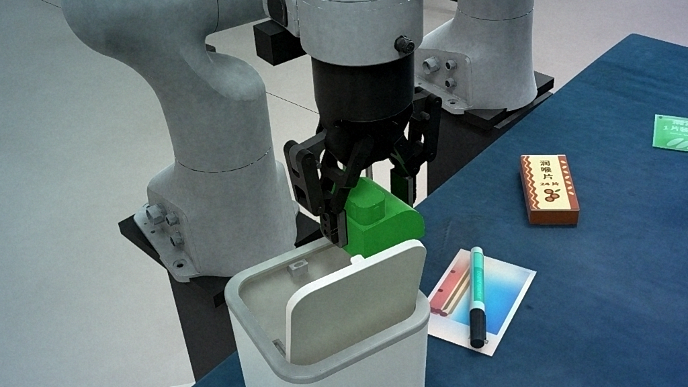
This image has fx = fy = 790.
(1) the spot at (357, 97) further from lens than the teal marker at (478, 266)
A: Yes B: No
Solution: B
(2) The spot at (320, 185) is less than 1 m from camera, true?
A: Yes B: No
Solution: A
(3) What's the depth of the spot at (368, 199) in this frame?
A: 0.616 m B: 0.352 m C: 1.081 m D: 0.201 m
Solution: A
(4) Tell me the depth offset from the spot at (434, 113) to the spot at (456, 304).
A: 0.236 m B: 0.166 m
Solution: A
